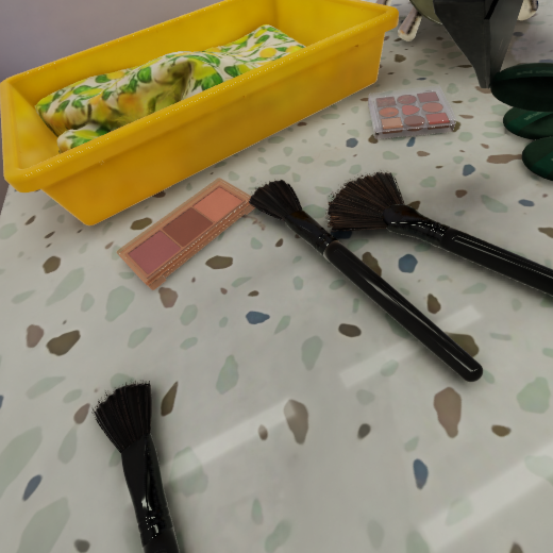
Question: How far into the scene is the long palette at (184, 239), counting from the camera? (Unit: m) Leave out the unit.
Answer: 0.219

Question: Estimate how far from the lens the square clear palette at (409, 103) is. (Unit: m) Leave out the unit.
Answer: 0.263

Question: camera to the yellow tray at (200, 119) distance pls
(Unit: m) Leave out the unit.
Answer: 0.245

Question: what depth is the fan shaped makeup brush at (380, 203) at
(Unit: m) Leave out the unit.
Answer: 0.203

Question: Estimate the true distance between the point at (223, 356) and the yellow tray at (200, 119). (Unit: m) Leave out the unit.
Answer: 0.198

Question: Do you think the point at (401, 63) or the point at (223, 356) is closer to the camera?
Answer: point at (223, 356)

